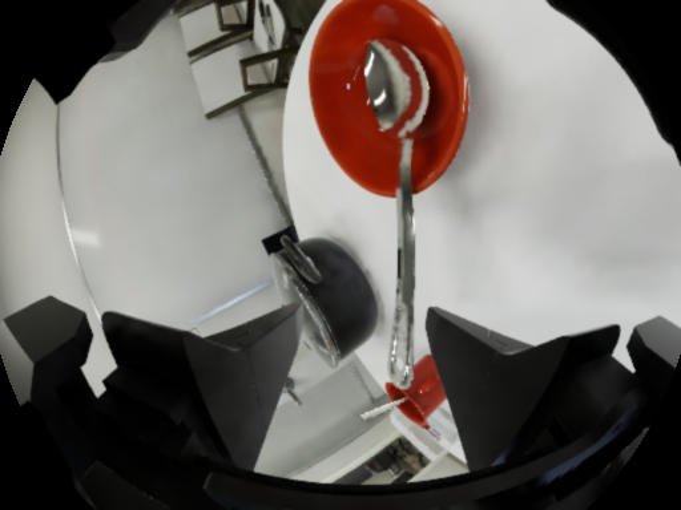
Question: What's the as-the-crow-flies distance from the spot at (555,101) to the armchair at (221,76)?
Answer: 1533 mm

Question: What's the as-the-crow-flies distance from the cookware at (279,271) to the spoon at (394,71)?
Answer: 323 mm

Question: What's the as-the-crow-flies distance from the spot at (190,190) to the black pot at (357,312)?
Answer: 1143 mm

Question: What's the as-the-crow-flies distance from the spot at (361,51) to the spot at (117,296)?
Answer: 1430 mm

